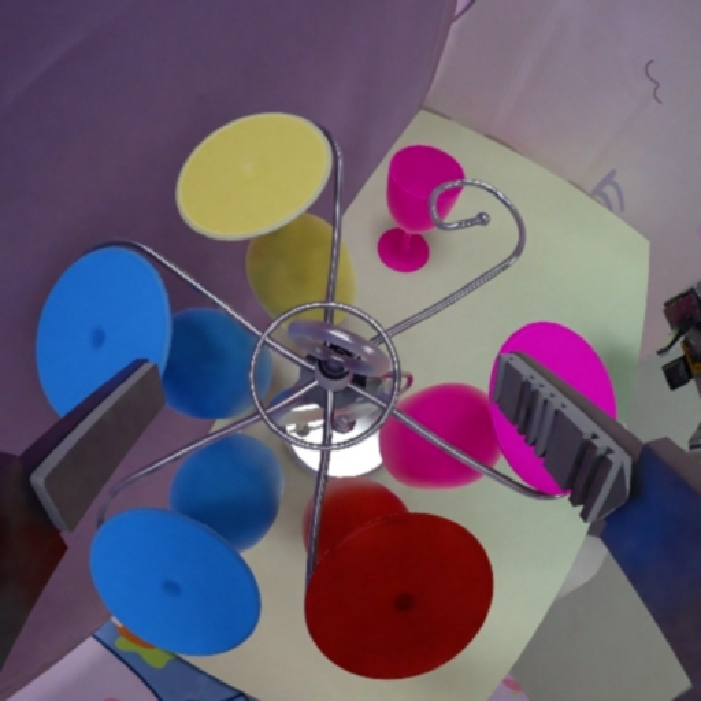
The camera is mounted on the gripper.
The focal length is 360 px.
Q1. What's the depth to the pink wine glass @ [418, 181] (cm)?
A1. I'd say 40.1 cm.

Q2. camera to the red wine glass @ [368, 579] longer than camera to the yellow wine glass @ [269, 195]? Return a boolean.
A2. False

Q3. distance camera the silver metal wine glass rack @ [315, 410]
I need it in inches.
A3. Around 9.9 in.

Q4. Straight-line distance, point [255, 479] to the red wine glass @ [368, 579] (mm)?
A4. That's roughly 116 mm.

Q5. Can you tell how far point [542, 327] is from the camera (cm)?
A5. Roughly 14.4 cm from the viewpoint.

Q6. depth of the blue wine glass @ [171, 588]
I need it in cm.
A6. Looks like 11.2 cm.

